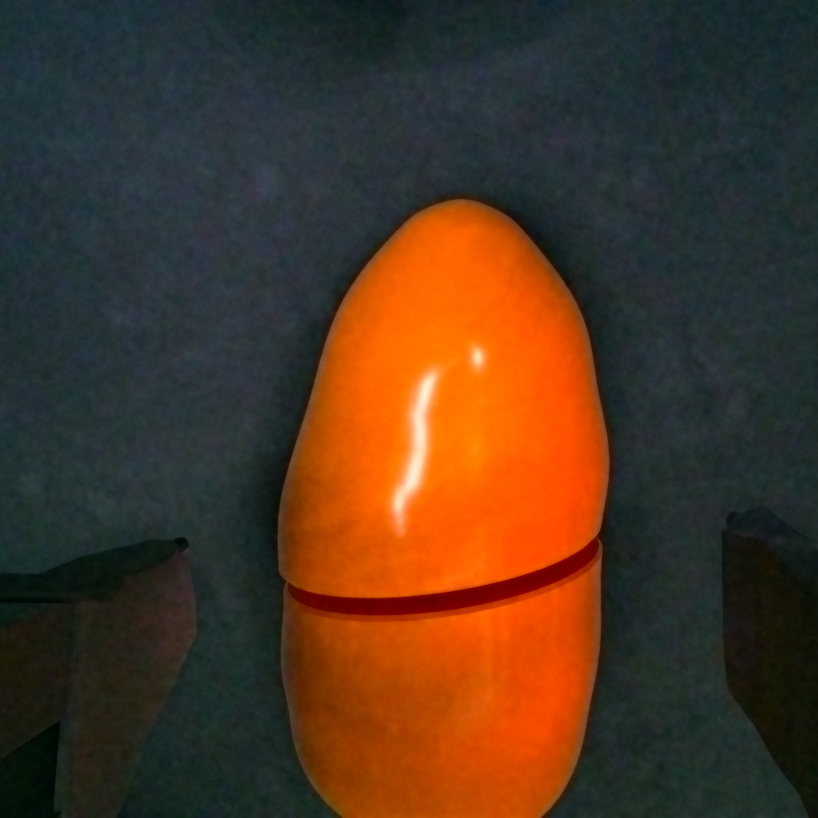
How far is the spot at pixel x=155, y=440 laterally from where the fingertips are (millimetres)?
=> 37 mm to the left.
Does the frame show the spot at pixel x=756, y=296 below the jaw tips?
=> No.
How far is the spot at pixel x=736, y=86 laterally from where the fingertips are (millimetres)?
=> 34 mm to the right.
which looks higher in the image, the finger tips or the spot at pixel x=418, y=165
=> The spot at pixel x=418, y=165.
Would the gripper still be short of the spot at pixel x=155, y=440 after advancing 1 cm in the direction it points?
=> Yes
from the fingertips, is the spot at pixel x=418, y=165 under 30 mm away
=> No
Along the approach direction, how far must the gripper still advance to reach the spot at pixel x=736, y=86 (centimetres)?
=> Approximately 2.2 cm.
